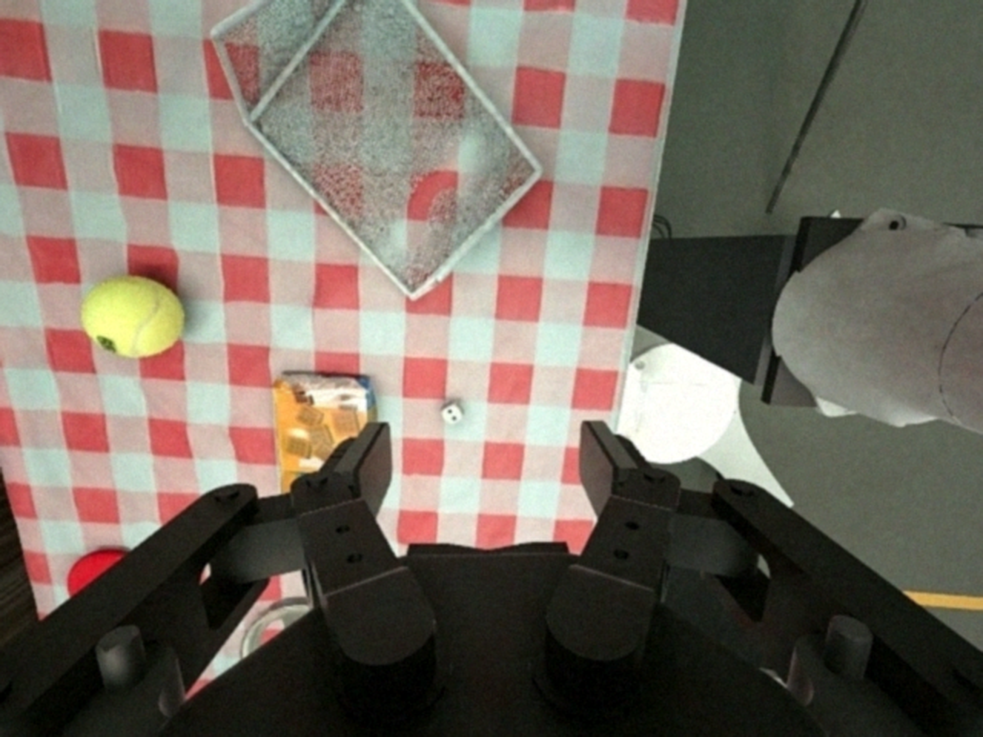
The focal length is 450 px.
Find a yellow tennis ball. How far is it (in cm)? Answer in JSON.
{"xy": [106, 313], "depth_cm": 33.9}
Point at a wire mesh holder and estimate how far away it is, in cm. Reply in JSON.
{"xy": [258, 6], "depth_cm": 27.8}
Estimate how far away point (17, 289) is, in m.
0.395
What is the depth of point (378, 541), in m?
0.078
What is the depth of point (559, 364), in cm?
42.4
